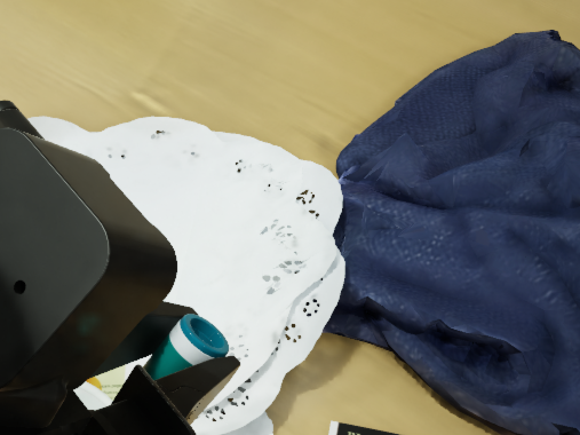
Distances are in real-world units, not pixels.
The direct distance between the spot at (441, 251) and the spot at (518, 362) works out to 0.075 m.
The spot at (301, 276) lies at roughly 0.598 m from the camera.
The spot at (298, 416) has a depth from the camera of 0.578 m.
Relative to the camera, the spot at (446, 148) sits at a depth of 0.681 m.
The straight-line distance between the spot at (446, 148) and the spot at (301, 276) is 0.147 m.
The spot at (516, 212) and the spot at (457, 81) sit about 0.161 m from each other.
Out of the spot at (518, 362) and the spot at (457, 81), closest to the camera is the spot at (518, 362).
The z-distance from the camera to the spot at (516, 212) is 0.603 m.
